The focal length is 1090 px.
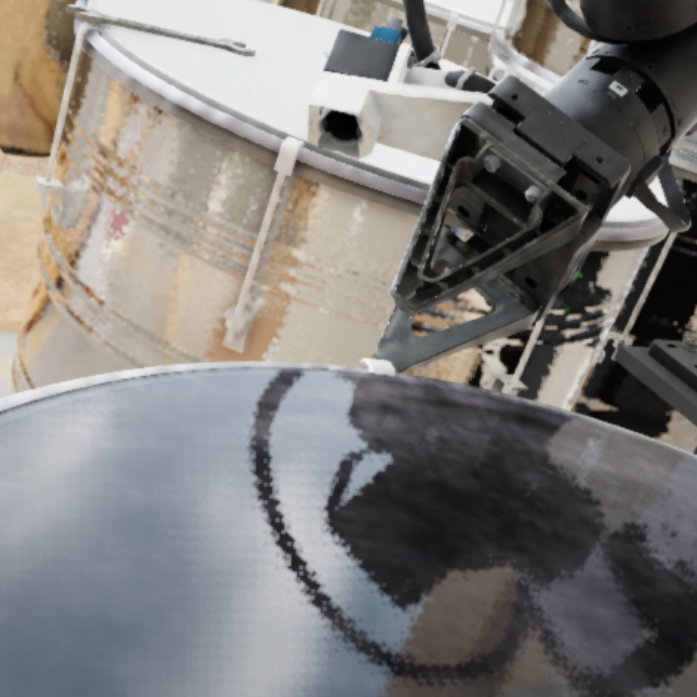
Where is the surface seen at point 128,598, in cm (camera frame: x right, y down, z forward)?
(-4.7, 5.4, 23.2)

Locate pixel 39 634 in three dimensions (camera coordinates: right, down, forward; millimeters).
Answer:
(-61, 57, 214)

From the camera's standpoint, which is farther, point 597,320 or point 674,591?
point 597,320

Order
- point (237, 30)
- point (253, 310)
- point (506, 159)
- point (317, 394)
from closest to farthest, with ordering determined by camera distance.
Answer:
1. point (317, 394)
2. point (506, 159)
3. point (253, 310)
4. point (237, 30)

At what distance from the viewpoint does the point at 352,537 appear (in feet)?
0.918

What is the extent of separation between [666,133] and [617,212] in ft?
0.784

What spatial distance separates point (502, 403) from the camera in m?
0.385

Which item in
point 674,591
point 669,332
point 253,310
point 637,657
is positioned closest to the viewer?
point 637,657

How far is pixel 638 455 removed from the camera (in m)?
0.383

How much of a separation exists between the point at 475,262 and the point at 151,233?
0.318 metres

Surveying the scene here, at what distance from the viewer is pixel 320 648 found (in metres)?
0.237

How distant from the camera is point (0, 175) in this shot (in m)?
1.607

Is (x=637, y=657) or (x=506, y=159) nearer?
(x=637, y=657)

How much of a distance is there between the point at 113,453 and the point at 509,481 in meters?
0.124

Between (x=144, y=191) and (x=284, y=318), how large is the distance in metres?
0.120

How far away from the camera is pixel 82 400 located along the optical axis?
11.70 inches

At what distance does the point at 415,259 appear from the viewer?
42.6cm

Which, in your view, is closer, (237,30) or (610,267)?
(610,267)

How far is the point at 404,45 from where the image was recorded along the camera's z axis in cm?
48.7

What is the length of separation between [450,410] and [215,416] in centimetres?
9.0

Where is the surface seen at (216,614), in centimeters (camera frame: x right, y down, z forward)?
(-2.9, 5.8, 23.6)

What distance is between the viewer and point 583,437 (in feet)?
1.250

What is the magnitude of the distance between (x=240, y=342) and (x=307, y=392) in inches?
13.23
